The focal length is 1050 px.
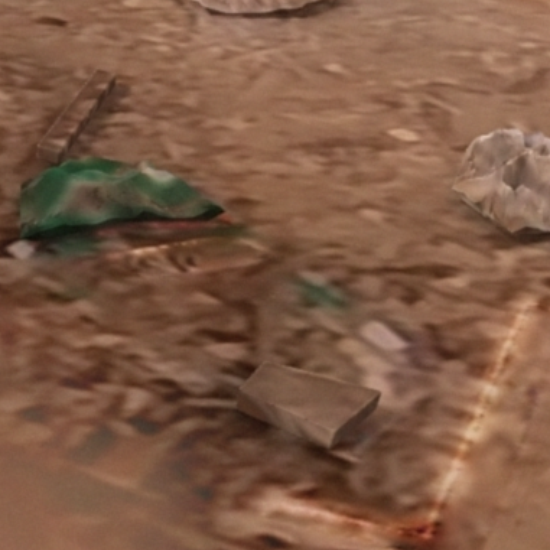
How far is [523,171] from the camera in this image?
43.5 centimetres

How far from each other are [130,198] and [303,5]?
0.219m

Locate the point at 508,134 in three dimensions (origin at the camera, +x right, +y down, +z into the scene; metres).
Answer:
(0.101, -0.060, 0.454)

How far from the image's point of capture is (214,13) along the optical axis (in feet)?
1.770

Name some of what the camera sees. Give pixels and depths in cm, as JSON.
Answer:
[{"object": "wood offcut", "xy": [282, 397], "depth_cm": 31.2}, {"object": "crumpled paper", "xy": [516, 192], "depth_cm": 42.3}, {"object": "green wrapper scrap", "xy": [159, 198], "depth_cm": 39.3}]

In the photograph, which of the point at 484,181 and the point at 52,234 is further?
the point at 484,181

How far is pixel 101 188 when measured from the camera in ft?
1.245

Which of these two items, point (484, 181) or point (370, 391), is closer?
point (370, 391)

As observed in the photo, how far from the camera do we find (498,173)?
42.7 centimetres

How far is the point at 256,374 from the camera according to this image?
12.54 inches

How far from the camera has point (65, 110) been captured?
1.401 feet

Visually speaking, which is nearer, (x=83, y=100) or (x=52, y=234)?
(x=52, y=234)

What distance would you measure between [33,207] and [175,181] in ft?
0.175

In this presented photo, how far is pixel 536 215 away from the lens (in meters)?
0.423

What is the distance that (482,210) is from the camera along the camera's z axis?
0.431 meters

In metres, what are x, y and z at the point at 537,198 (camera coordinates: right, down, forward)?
(0.107, -0.031, 0.424)

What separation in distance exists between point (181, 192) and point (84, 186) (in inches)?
1.44

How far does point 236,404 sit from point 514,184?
0.591 ft
